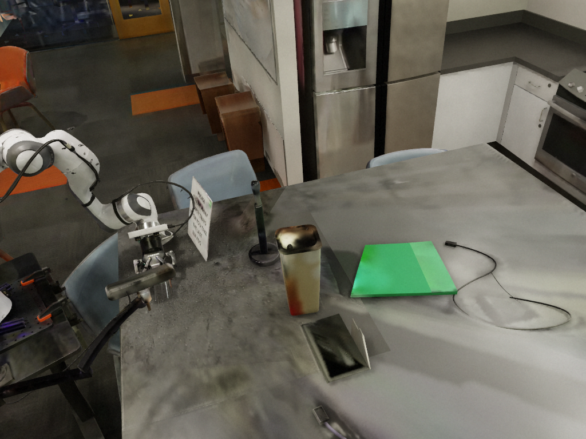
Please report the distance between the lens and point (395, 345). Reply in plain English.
About 4.8 ft.

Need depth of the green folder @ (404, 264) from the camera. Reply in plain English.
Approximately 5.6 ft.

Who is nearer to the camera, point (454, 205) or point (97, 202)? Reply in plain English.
Point (97, 202) is nearer.

